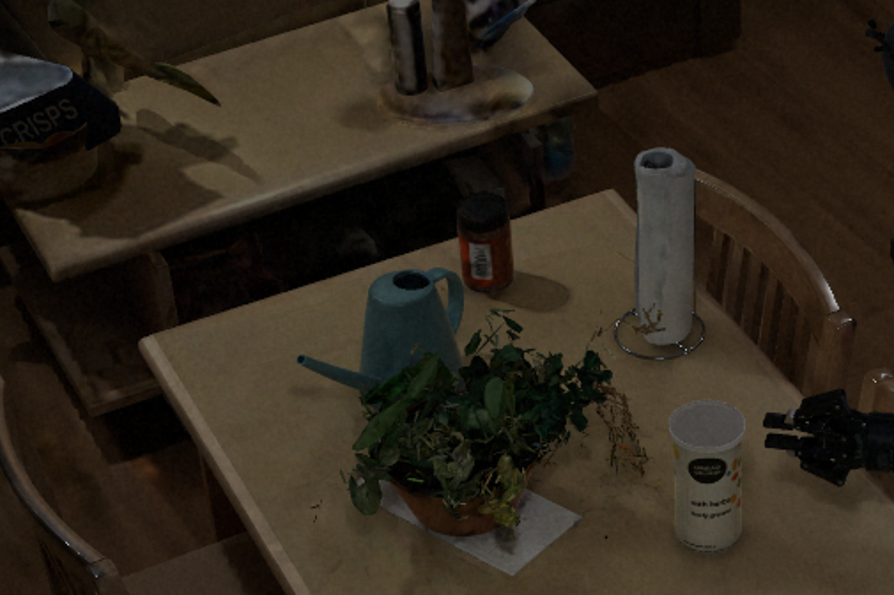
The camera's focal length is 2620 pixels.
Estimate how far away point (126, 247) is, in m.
4.469
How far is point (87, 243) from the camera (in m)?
4.476
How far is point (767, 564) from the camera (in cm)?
326.6
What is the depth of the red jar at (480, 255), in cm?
370.8
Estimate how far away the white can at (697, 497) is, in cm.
324.6
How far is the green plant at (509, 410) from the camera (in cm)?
328.0
